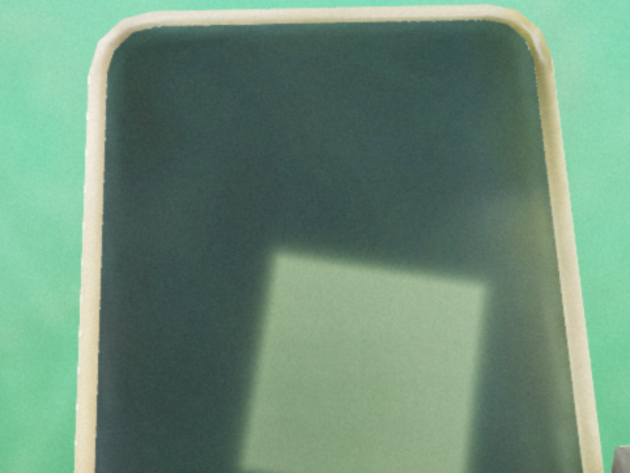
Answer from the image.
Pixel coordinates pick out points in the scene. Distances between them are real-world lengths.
* **Distance (the spot at (20, 139), the spot at (207, 34)):** 120 millimeters
* **Distance (the spot at (592, 417), the spot at (194, 94)):** 82 millimeters
* **Distance (the spot at (545, 439), the spot at (18, 425)):** 153 millimeters
* **estimated depth of the spot at (592, 417):** 109 millimeters
* **the spot at (462, 456)-the spot at (20, 139) closer to camera:** the spot at (462, 456)
* **closer to viewer the spot at (18, 425) vs the spot at (545, 439):** the spot at (545, 439)
* **the spot at (194, 94) z distance from camera:** 120 millimeters
* **measured depth of the spot at (207, 34):** 122 millimeters
